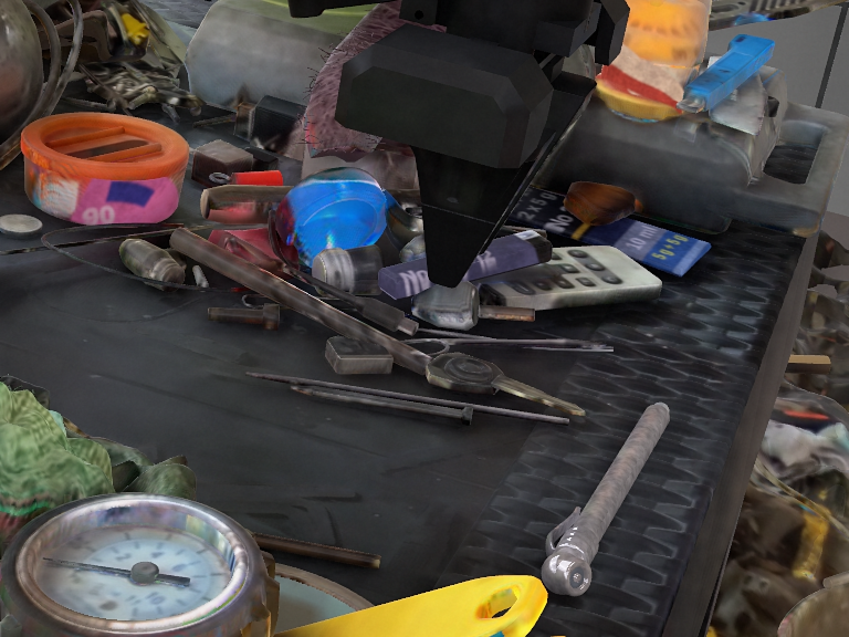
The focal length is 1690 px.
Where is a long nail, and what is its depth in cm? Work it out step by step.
Pixel: (454, 414)
Edge pixels: (303, 393), (471, 416)
Apparent size = sqrt((471 - 303)^2 + (416 - 393)^2) = 170 px
True size ≈ 6.2 cm
Depth = focal length * true size / apparent size = 1690 * 6.2 / 170 = 61.6 cm
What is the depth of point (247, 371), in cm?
62.7
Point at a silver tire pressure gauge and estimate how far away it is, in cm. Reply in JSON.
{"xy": [562, 563], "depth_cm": 51.1}
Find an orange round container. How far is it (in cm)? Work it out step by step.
Pixel: (81, 164)
Edge pixels: (24, 169), (185, 169)
Apparent size = 185 - 24 = 161 px
True size ≈ 6.8 cm
Depth = focal length * true size / apparent size = 1690 * 6.8 / 161 = 71.4 cm
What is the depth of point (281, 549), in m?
0.516
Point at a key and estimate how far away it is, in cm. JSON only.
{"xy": [440, 371], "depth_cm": 63.9}
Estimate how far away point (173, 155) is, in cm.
73.0
